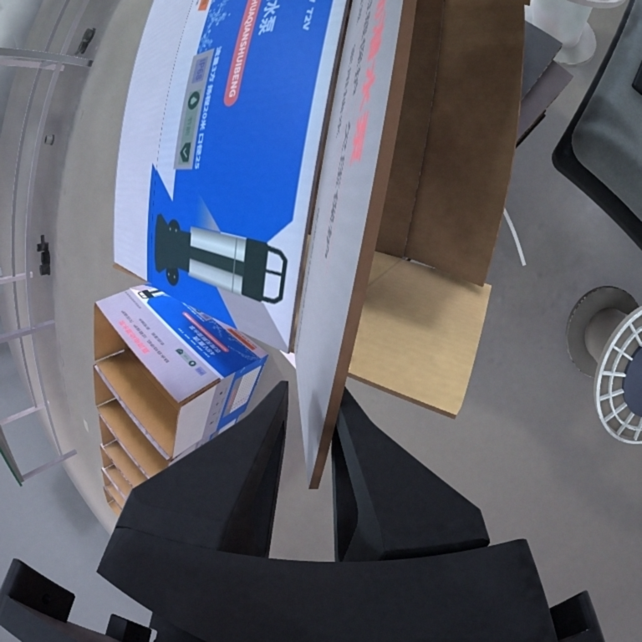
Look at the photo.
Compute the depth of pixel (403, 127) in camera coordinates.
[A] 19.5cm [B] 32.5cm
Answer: [B]
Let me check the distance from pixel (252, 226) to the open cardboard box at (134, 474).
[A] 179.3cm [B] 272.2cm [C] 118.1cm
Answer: [C]
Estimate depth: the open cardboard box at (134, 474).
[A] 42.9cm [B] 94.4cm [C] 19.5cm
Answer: [B]
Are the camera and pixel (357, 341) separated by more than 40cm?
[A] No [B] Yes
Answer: [A]
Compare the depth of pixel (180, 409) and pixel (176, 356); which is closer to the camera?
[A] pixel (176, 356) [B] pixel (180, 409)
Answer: [B]
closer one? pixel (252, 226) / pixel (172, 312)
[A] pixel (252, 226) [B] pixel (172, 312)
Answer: [A]
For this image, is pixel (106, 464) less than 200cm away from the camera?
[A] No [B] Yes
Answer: [B]
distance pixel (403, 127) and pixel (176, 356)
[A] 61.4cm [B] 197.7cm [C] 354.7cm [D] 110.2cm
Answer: [A]
